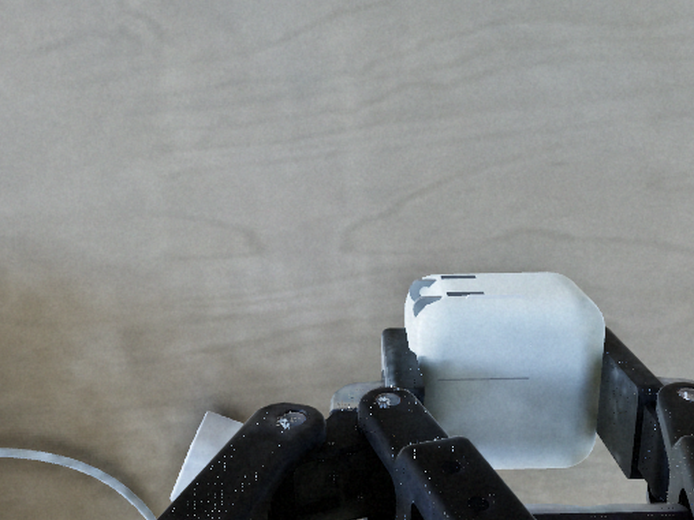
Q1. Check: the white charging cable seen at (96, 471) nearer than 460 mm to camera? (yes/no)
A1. yes

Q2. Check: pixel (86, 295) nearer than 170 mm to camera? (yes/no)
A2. no

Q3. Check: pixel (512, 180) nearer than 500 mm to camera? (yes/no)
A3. yes

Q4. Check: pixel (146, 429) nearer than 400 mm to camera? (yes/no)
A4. yes

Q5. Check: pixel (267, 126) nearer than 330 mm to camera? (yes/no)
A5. yes

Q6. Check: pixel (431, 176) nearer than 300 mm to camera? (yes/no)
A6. yes

